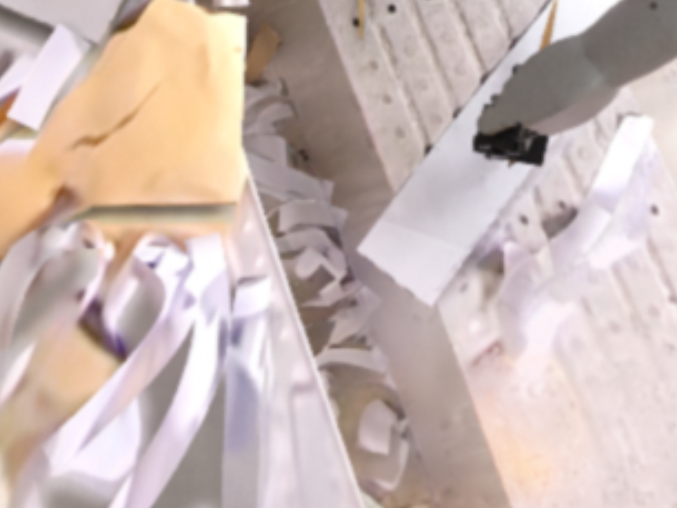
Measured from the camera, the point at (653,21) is 1.91m away.
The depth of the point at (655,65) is 1.95m.
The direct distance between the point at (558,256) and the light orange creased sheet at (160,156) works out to 0.64m.
